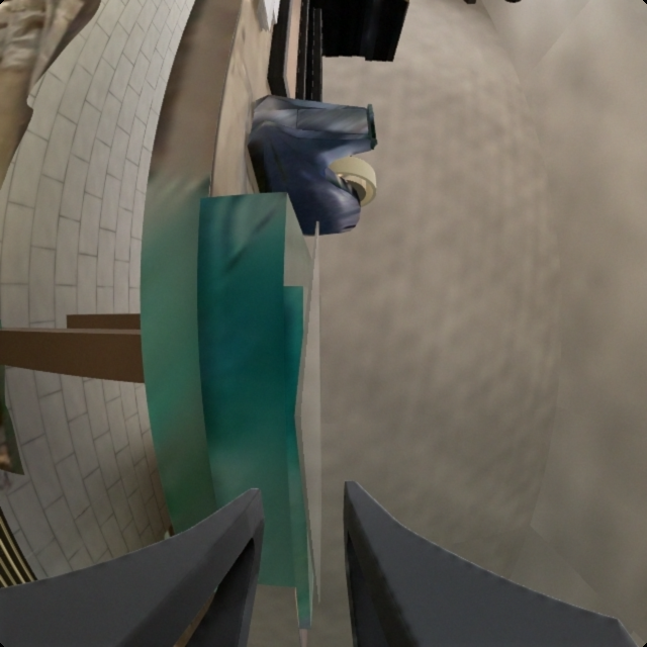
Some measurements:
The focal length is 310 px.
The distance from the camera to the surface at (385, 45) comes out to 30.1 inches.
Between the glass pane near (308, 318) and the surface at (375, 527), the more distant from the lens is the glass pane near (308, 318).
Measured in 3D, the distance from the blue tape dispenser near (290, 135) to the glass pane near (308, 318) is 6.9 inches.
The blue tape dispenser near (290, 135) appears at a camera distance of 9.0 inches.
